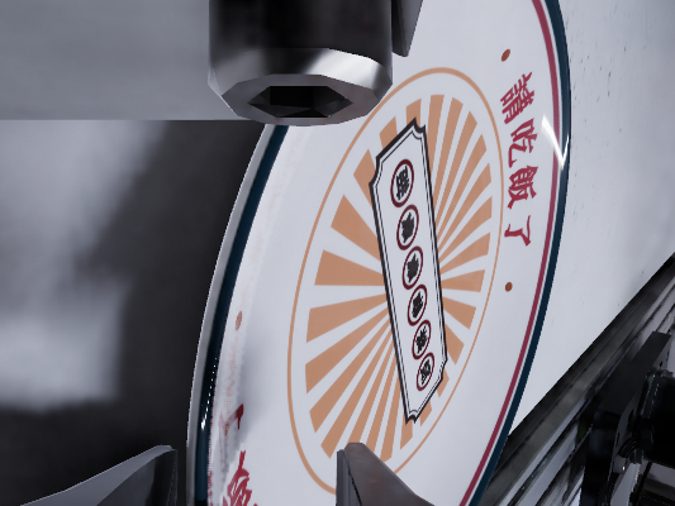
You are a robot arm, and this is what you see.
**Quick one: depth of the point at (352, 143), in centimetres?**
Roughly 14.9 centimetres from the viewpoint.

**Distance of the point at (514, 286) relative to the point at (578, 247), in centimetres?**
About 12.8 centimetres, straight-line.

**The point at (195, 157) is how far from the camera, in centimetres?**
About 11.9 centimetres.

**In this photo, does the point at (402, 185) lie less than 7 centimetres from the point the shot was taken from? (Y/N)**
N

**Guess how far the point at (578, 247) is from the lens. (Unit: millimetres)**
The point at (578, 247) sits about 359 millimetres away.

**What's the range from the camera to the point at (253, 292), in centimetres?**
12.7 centimetres or so.

